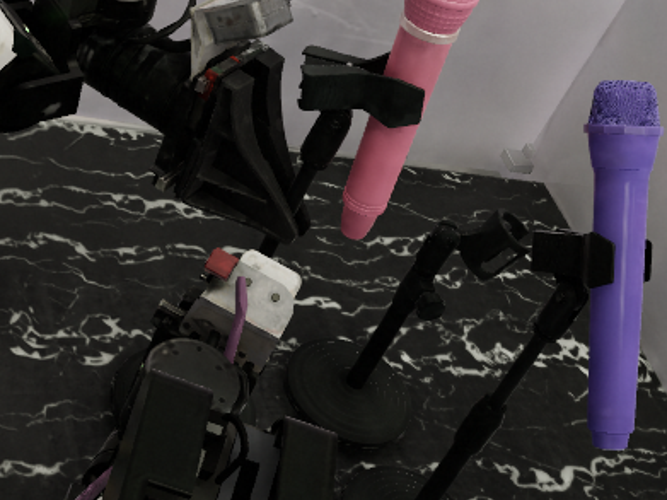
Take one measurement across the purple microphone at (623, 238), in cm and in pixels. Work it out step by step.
Physical size ≈ 23.4 cm
Edge pixels: (623, 80), (623, 448)
Size in the image = 448 − 80 = 368 px
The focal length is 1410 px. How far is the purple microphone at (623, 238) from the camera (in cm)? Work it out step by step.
Distance from the camera = focal length × physical size / size in the image = 1410 × 23.4 / 368 = 89.7 cm
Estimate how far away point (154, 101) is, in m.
0.928
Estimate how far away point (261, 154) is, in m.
0.931
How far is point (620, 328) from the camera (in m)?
0.892
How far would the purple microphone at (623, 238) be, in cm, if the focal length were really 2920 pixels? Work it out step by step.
Distance from the camera = focal length × physical size / size in the image = 2920 × 23.4 / 368 = 185.7 cm
